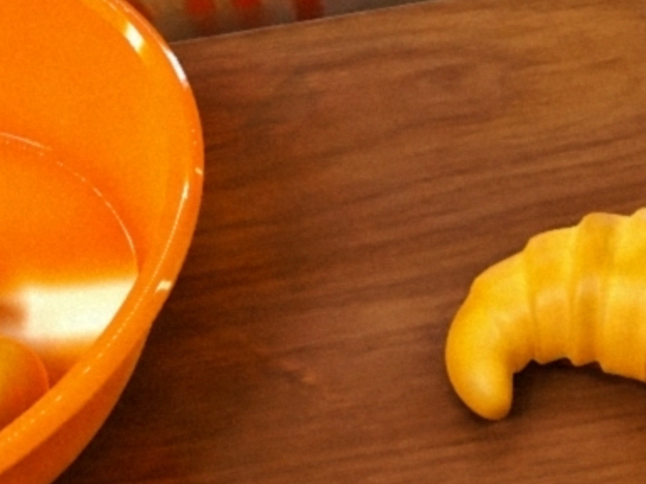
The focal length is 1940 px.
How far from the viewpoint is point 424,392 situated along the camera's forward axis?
15.15 inches

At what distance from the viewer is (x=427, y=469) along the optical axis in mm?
373

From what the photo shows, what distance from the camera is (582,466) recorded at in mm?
367

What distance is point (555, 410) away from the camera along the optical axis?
376 millimetres

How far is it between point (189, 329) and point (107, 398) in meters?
0.04

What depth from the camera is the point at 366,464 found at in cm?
37.6

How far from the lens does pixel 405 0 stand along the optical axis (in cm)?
47.9

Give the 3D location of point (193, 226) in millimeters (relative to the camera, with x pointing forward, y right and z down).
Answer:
(367, -24, -3)

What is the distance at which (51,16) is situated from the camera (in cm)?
42.5

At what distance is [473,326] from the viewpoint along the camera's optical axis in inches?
14.78

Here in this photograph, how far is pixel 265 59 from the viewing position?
1.490 ft

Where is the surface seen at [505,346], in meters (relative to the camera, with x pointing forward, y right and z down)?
(0.374, 0.035, 0.020)

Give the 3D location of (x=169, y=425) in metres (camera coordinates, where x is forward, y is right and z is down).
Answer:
(0.390, -0.030, 0.037)
